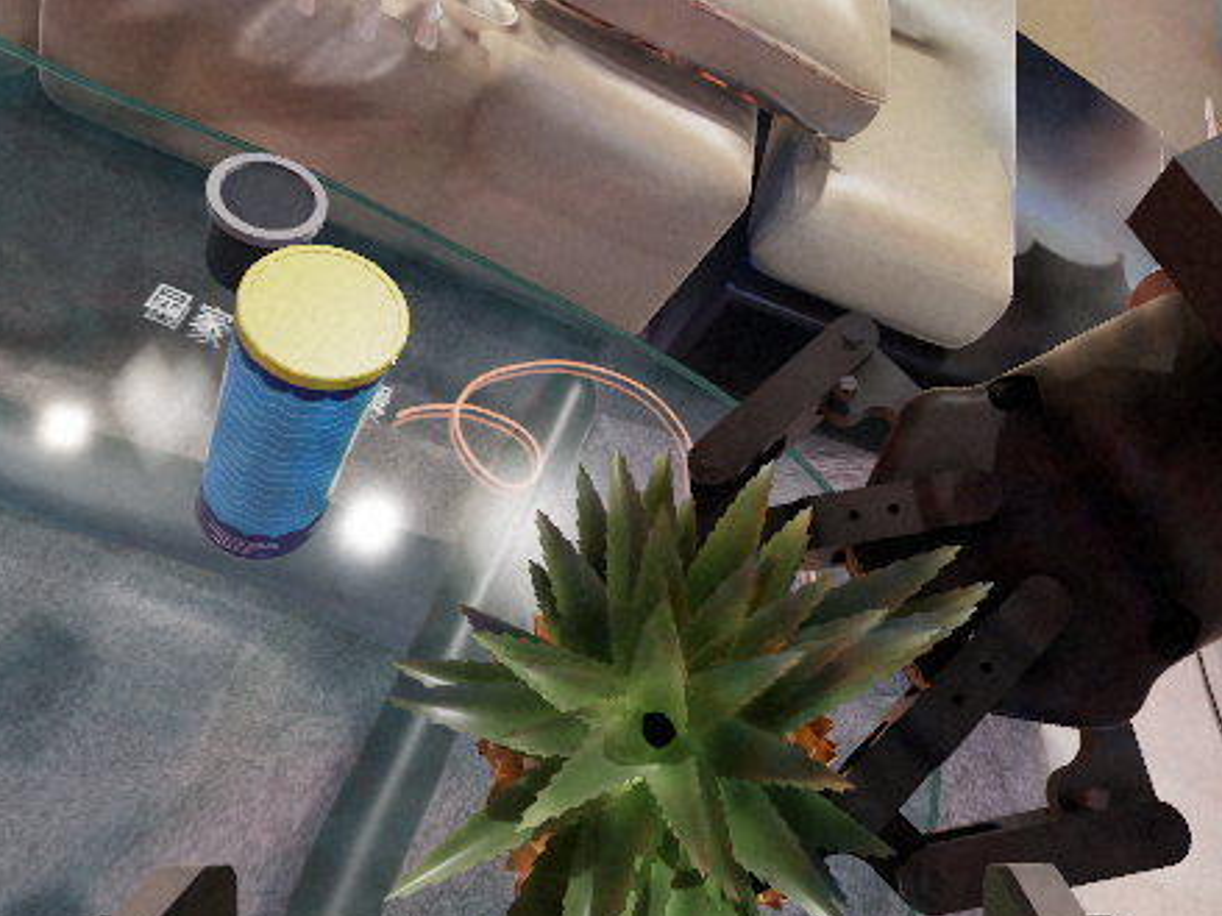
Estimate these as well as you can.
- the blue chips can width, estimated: 65mm.
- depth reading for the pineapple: 166mm.
